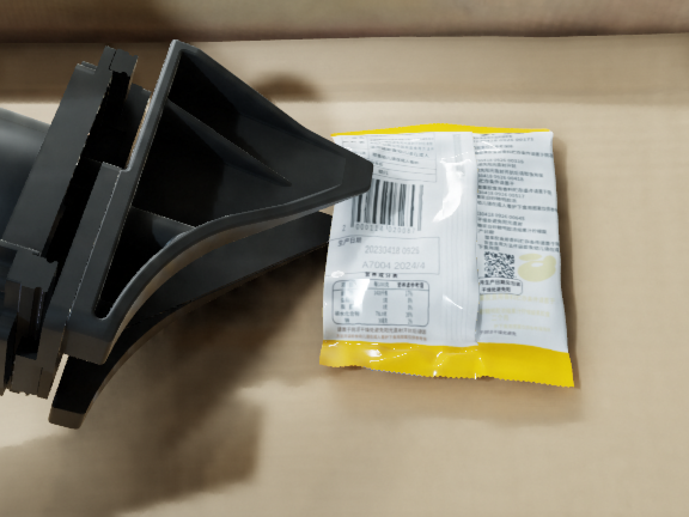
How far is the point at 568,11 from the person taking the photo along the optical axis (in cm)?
35.0

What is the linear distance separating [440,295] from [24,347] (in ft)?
0.454

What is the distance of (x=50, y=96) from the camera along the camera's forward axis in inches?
14.29

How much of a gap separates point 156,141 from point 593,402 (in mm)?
168

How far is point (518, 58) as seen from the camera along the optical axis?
35.6cm

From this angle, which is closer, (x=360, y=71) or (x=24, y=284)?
(x=24, y=284)

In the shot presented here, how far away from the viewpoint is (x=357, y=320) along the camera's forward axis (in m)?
0.286

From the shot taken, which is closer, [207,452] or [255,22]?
[207,452]

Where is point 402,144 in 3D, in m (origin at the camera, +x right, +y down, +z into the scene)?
(0.023, -0.045, 0.316)

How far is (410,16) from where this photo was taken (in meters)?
0.358

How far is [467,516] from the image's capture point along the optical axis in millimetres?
259

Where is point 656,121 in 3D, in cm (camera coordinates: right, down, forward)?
(12.7, -5.6, 33.3)

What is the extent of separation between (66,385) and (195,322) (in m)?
0.061

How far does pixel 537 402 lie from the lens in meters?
0.277

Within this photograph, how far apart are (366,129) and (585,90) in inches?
3.70

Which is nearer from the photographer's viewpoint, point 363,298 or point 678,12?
point 363,298

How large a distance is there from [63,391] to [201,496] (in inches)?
2.27

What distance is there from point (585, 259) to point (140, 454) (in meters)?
0.176

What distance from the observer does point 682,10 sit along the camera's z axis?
34.7 cm

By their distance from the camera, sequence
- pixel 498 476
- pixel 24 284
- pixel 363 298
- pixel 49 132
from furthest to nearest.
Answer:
pixel 363 298
pixel 498 476
pixel 49 132
pixel 24 284

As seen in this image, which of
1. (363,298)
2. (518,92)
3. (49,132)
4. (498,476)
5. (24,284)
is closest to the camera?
(24,284)

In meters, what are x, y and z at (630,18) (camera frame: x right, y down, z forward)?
(0.123, -0.103, 0.351)

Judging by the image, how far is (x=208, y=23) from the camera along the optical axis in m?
0.366
